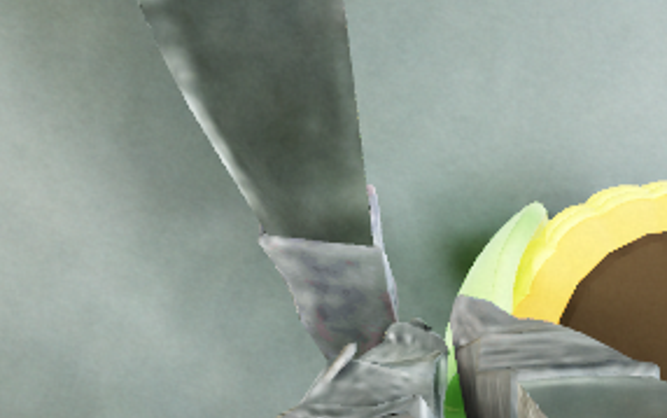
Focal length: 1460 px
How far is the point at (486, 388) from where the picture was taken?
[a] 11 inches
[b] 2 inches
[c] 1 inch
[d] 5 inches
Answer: d
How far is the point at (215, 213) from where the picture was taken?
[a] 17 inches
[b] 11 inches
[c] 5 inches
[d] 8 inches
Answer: d
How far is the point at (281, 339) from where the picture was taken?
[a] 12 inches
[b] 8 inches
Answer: b
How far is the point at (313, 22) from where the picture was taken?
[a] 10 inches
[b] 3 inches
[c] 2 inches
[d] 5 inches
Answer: d
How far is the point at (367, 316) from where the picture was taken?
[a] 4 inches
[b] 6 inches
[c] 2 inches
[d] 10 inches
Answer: b
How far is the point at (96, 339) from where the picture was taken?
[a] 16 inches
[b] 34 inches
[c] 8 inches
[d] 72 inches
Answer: c
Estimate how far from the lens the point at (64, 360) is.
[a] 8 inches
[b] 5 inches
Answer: a
